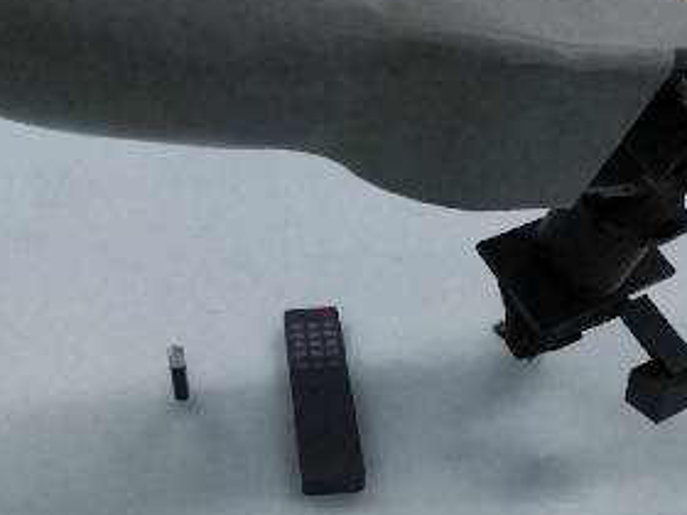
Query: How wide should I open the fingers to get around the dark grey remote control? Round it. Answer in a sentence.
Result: Edge to edge, the dark grey remote control spans 4 centimeters.
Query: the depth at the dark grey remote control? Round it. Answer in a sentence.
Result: The camera is separated from the dark grey remote control by 58 centimeters.
